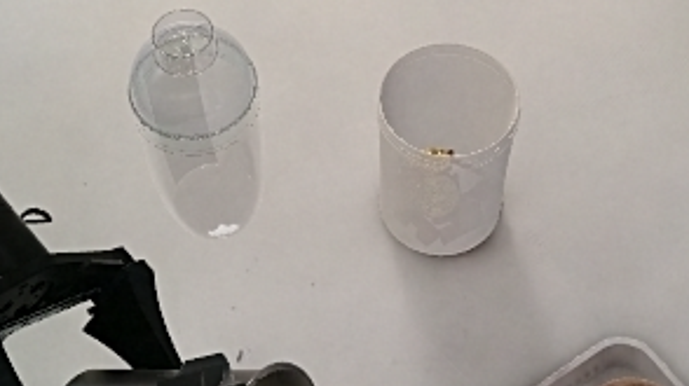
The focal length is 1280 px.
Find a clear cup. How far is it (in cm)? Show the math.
Location: (223, 202)
Opposite edges: (152, 178), (264, 160)
Size in pixels = √((264 − 152)² + (178 − 160)²) = 113 px
Actual size ≈ 8.0 cm
Distance from the camera = focal length × actual size ÷ size in pixels = 1280 × 8.0 ÷ 113 = 90.6 cm
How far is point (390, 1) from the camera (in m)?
1.095
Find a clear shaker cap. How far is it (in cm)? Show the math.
Location: (219, 83)
Opposite edges: (140, 48), (245, 115)
Size in pixels = √((245 − 140)² + (115 − 48)²) = 125 px
Actual size ≈ 8.0 cm
Distance from the camera = focal length × actual size ÷ size in pixels = 1280 × 8.0 ÷ 125 = 81.9 cm
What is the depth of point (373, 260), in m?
0.958
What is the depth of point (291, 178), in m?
0.997
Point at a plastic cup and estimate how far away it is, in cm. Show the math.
Location: (472, 113)
Opposite edges: (380, 148), (510, 148)
Size in pixels = 510 − 380 = 130 px
Actual size ≈ 9.0 cm
Distance from the camera = focal length × actual size ÷ size in pixels = 1280 × 9.0 ÷ 130 = 88.6 cm
